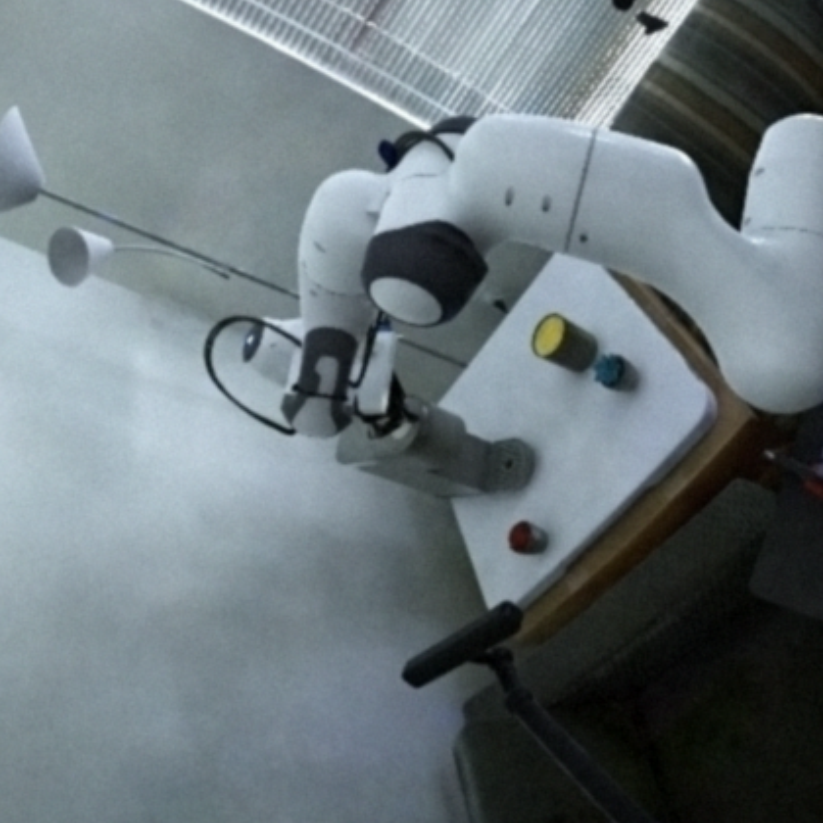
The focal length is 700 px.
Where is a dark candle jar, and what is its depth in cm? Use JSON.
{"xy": [559, 336], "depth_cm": 127.2}
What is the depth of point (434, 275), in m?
0.572
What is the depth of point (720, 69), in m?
1.208
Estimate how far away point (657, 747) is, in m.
1.051
